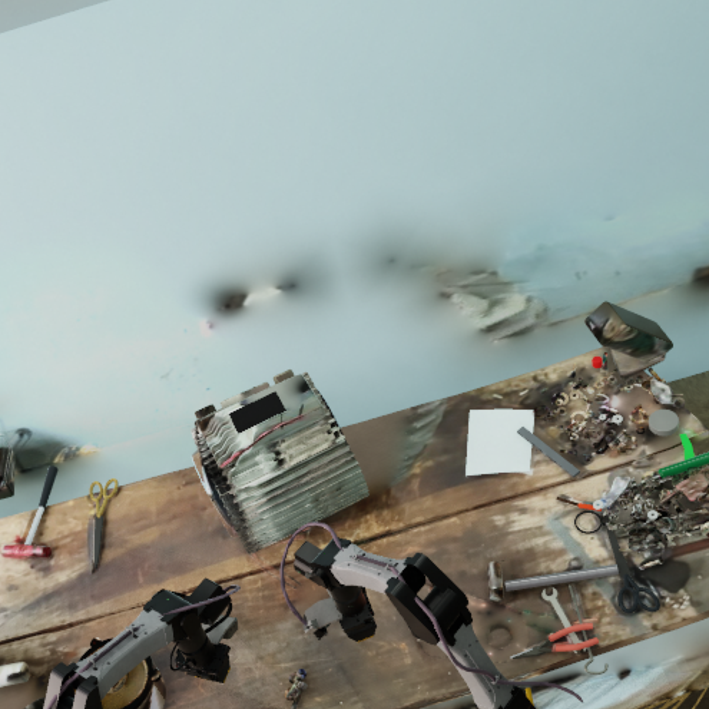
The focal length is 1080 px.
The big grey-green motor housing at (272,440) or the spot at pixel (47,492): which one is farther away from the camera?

The spot at pixel (47,492)

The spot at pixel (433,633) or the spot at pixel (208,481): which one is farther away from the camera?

The spot at pixel (208,481)

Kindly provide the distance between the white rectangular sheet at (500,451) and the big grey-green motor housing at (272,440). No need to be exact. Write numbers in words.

Fifty-five centimetres

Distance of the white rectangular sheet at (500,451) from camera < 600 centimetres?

Yes

